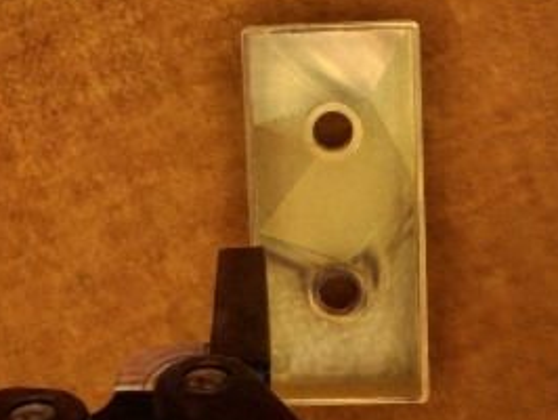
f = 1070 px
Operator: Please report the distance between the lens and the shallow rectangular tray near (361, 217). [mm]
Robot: 251 millimetres
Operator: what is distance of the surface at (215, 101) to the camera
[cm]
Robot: 24.9 centimetres
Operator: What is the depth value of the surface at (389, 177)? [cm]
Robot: 24.9 centimetres
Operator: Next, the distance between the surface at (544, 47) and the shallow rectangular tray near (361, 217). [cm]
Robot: 5.8 centimetres
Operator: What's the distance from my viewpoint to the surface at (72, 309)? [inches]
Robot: 10.3 inches
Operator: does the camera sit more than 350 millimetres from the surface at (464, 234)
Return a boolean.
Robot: false
